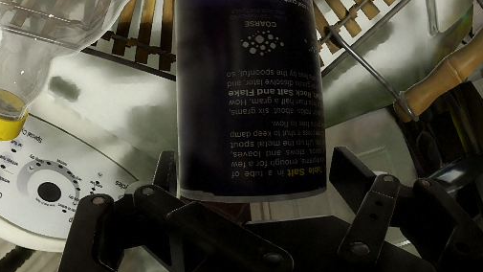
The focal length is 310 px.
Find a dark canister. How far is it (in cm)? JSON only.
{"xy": [232, 131], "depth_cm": 13.8}
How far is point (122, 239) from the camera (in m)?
0.112
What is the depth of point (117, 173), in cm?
43.2
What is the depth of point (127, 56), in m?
0.307
